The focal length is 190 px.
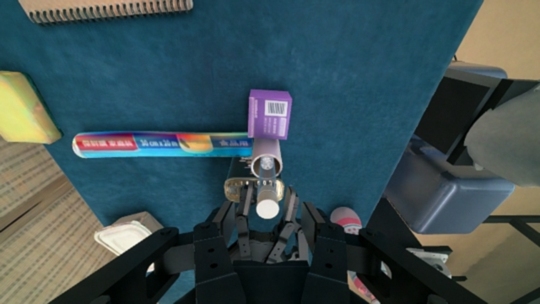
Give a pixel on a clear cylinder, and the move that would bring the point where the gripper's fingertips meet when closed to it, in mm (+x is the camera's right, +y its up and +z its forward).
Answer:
[264, 185], offset (-4, 15, 42)

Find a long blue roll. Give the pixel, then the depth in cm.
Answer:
(153, 140), 31.1 cm

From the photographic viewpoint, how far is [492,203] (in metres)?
0.453

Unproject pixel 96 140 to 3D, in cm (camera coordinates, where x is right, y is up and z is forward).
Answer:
(-28.8, 1.9, 30.7)

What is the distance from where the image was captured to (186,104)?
31.5 centimetres

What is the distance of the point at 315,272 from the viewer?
0.203ft

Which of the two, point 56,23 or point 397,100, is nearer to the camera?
point 56,23

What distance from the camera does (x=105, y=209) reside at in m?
0.446

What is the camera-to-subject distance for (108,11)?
23.7cm

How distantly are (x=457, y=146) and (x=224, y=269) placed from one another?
515 mm

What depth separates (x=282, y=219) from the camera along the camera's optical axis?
24.7 cm

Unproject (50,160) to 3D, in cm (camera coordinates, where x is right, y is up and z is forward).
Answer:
(-82.2, -3.0, 69.2)

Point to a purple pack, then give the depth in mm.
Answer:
(271, 103), 273 mm

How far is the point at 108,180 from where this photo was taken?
0.399m

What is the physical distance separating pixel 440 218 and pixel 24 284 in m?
1.263

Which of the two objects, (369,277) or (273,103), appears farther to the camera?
(273,103)

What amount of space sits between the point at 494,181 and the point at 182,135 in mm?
691

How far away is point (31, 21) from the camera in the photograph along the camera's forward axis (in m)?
0.248

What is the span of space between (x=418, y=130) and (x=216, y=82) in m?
0.491

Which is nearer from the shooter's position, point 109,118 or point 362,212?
point 109,118
